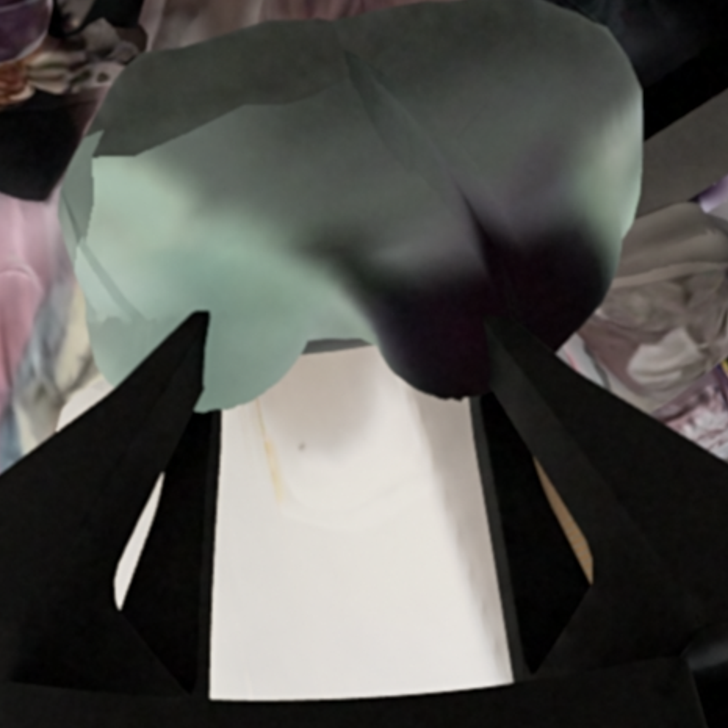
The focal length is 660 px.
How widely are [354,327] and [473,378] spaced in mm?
25

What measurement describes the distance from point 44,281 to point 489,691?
0.65 m

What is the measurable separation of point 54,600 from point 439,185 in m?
0.08

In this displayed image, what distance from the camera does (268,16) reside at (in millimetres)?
340

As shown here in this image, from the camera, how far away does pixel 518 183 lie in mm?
99

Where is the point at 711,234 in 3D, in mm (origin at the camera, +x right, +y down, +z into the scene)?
(208, -76, 353)

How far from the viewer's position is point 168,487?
10.2 cm

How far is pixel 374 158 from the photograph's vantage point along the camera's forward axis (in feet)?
0.30

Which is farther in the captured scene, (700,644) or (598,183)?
(598,183)

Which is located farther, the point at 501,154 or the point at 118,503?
the point at 501,154

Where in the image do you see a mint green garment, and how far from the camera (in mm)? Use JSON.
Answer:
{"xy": [353, 238], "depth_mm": 101}

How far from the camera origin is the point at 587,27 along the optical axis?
0.10 m

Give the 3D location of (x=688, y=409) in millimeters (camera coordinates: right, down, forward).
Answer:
(263, 40, 494)

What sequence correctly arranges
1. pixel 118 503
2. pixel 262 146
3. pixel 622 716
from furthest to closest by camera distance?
pixel 262 146
pixel 118 503
pixel 622 716

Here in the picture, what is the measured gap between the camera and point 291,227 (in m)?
0.10

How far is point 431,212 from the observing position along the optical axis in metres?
0.10

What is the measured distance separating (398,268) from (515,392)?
2.9 centimetres

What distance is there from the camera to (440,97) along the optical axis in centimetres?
8.8
